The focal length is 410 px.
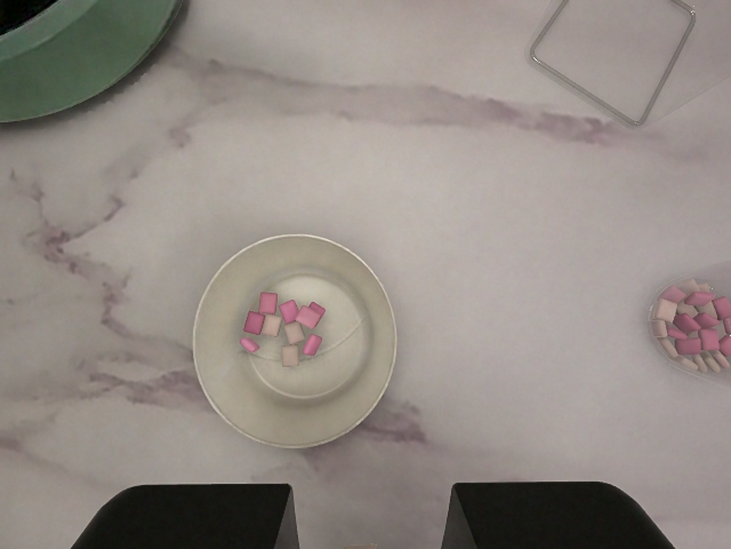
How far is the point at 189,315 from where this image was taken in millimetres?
288

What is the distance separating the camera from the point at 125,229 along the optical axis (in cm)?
29.4

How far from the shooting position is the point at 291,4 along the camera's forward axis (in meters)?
0.32

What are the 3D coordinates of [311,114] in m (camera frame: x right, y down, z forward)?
(-0.040, -0.118, 0.306)

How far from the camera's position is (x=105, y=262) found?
292 mm

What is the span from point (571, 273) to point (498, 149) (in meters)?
0.10

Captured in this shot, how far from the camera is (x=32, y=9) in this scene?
0.24m

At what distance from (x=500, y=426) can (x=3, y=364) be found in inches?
13.48

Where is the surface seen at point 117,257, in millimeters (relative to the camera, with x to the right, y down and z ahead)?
(-175, -12, 292)

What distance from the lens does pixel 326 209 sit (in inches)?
11.75

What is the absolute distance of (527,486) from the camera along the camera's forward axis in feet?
0.15

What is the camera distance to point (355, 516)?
0.903 feet

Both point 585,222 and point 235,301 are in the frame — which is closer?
point 235,301

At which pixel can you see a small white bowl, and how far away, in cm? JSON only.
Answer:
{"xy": [262, 394], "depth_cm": 27.5}

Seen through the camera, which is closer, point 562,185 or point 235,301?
point 235,301

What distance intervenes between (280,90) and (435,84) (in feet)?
0.38

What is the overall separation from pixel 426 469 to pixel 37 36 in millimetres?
360
